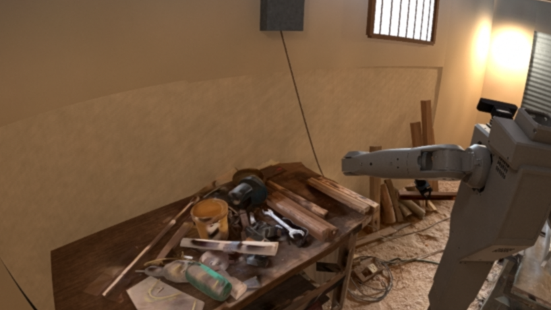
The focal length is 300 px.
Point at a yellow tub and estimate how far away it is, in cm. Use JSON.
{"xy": [206, 210], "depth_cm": 134.7}
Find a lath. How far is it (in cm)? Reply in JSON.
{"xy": [195, 199], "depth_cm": 165.5}
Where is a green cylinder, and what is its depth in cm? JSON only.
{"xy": [202, 282], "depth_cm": 108.6}
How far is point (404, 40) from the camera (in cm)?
256.4
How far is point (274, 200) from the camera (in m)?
1.62
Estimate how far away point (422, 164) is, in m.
1.01
